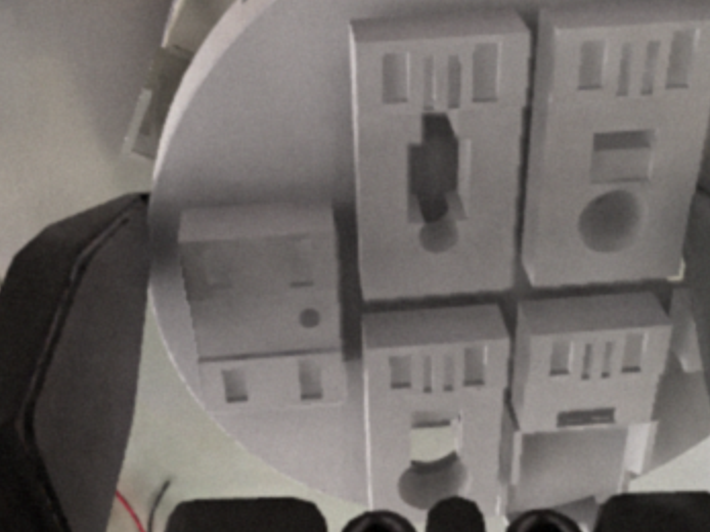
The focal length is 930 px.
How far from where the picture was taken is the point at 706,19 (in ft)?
0.358

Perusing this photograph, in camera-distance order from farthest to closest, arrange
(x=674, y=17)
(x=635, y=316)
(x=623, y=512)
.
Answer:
(x=635, y=316) → (x=674, y=17) → (x=623, y=512)

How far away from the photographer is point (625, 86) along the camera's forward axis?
11.4 centimetres

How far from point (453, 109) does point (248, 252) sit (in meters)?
0.032

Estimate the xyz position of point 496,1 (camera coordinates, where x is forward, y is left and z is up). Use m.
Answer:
(0.114, -0.017, 0.033)

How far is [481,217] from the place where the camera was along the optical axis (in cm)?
12.3

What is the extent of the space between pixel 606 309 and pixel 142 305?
67 millimetres

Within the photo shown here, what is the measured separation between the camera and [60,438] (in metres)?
0.094

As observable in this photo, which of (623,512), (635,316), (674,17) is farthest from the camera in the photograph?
(635,316)

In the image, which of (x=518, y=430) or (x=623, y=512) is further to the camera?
(x=518, y=430)

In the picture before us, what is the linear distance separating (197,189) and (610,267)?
58 millimetres

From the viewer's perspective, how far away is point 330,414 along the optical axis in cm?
14.9

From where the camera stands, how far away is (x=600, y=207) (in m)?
0.137

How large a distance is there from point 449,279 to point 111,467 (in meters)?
0.051

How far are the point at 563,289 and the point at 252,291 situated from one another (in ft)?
0.156

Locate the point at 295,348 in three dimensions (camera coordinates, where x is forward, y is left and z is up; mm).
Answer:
(132, 8, -12)

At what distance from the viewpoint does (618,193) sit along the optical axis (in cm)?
13.5

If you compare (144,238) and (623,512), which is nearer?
(623,512)

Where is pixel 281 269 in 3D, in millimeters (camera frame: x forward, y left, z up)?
(123, 10, 0)

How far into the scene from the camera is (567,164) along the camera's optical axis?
0.119 metres

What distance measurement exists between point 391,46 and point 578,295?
53 millimetres

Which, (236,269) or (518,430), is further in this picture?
(518,430)

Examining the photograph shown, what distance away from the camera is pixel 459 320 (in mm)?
136
